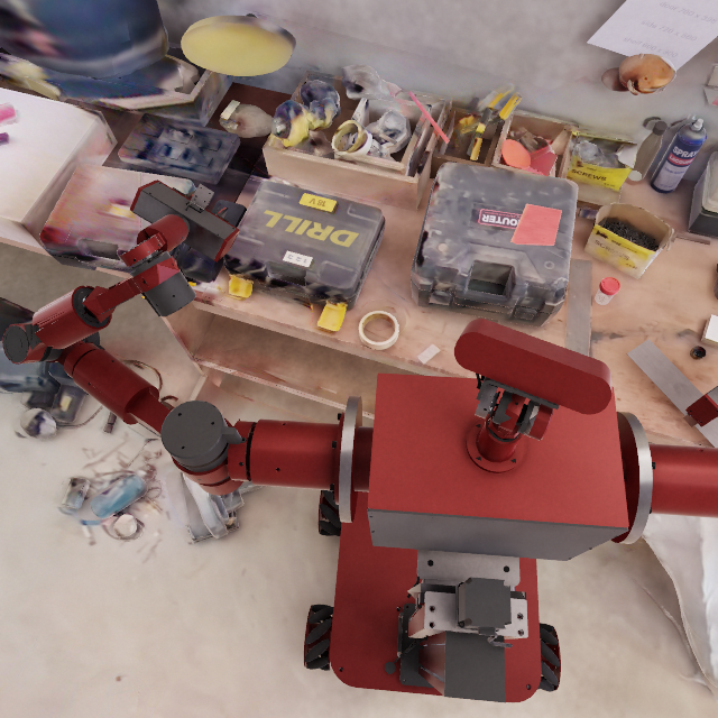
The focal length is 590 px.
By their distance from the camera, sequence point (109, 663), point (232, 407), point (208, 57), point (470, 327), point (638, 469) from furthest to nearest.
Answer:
point (232, 407) > point (109, 663) > point (208, 57) > point (638, 469) > point (470, 327)

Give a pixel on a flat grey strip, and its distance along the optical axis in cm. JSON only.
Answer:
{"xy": [678, 386], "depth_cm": 124.6}

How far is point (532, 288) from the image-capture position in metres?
1.245

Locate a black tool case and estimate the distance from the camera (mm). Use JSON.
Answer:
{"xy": [461, 258], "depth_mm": 1258}

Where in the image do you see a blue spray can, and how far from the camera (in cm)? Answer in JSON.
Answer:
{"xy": [684, 157], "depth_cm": 141.2}

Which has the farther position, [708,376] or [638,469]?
[708,376]

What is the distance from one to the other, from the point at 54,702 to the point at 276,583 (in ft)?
2.440

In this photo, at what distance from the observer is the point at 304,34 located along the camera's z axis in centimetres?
155.1

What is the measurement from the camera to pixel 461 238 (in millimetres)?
1281

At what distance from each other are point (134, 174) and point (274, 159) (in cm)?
35.3

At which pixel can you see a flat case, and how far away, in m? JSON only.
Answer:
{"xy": [212, 157], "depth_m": 1.604}

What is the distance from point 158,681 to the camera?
1829mm

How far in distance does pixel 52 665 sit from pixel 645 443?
75.94 inches

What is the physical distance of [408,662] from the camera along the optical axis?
1.507 m

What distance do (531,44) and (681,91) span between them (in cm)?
35.5

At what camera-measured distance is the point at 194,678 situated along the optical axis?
5.999 feet

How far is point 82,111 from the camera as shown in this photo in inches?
62.91

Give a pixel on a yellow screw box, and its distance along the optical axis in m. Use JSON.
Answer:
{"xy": [628, 259], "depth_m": 1.387}

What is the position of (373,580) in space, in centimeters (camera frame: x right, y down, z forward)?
(3.8, 60.0, 161.0)

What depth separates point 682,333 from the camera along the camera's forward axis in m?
1.352

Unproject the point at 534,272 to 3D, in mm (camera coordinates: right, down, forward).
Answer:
(364, -180, 1232)
